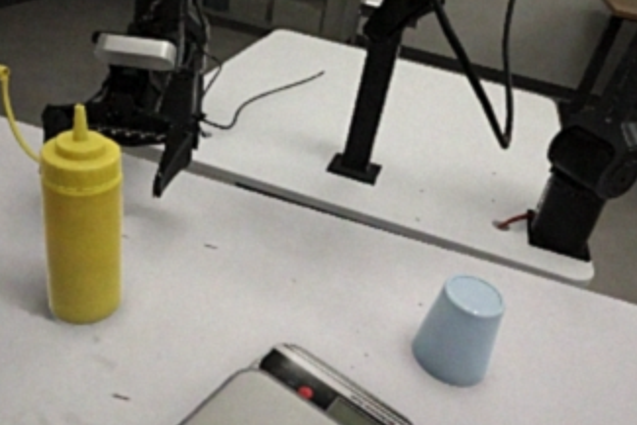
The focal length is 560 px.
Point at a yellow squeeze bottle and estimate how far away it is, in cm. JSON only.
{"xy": [81, 214], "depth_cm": 45.0}
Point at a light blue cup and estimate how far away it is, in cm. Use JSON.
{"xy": [461, 357], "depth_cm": 50.5}
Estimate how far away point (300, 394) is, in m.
0.458
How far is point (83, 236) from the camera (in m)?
0.460
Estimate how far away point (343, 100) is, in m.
1.086
